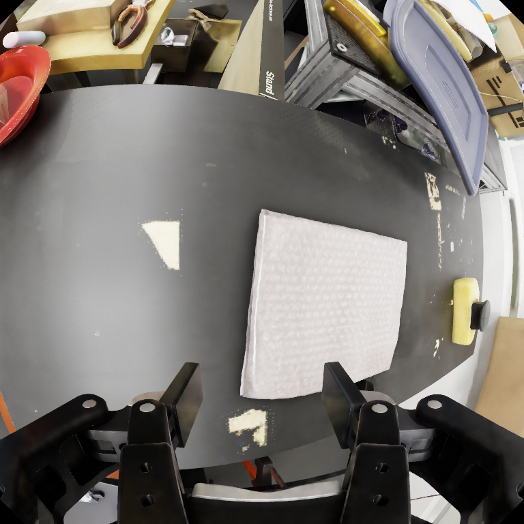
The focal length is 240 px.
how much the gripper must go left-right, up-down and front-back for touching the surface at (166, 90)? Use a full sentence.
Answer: Measured from the fingertips in the gripper frame, the surface at (166, 90) lies 11.5 centimetres to the left, 26.2 centimetres up and 12.0 centimetres forward.
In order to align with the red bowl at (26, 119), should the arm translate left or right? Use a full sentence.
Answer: For alignment with the red bowl, the direction of travel is left.
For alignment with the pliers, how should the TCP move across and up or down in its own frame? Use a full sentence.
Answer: Lining up the fingers on the pliers means moving them 15.5 centimetres to the left and 35.6 centimetres up.
